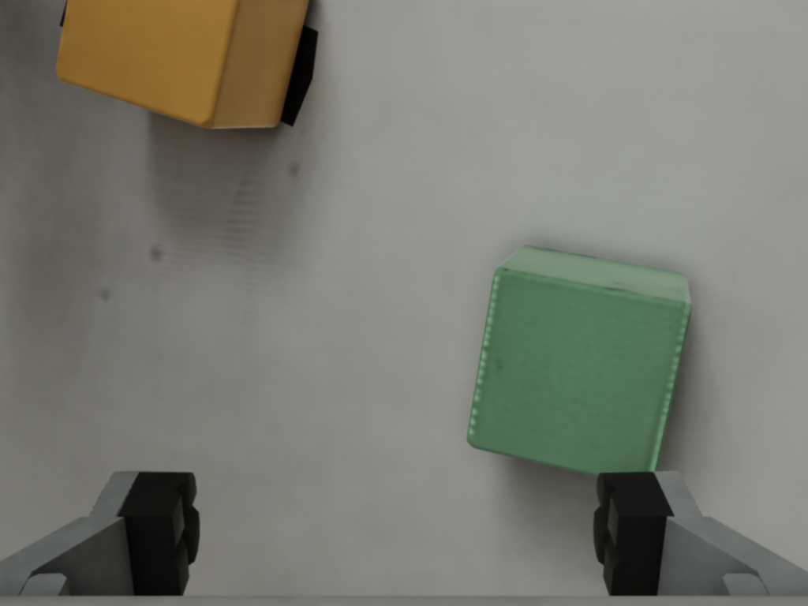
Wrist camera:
I'm trying to aim at the green block at pixel (611,376) — tell me the sideways and up/down shift. Tell me briefly.
You'd go 5.1 centimeters right and 0.3 centimeters up.
Relative to the gripper's current aim, how far over and up or down is the spot at pixel (193,28)? Tell me briefly.
Go 5.1 centimeters left and 8.0 centimeters up.
Lining up with the spot at pixel (712,177) — what's the left/right and up/down move for the gripper? Tell me briefly.
Move the gripper 8.5 centimeters right and 4.0 centimeters up.
Forward distance along the approach axis, fingertips to the green block at pixel (611,376)? Tell me briefly.
Estimated 4.8 centimeters.
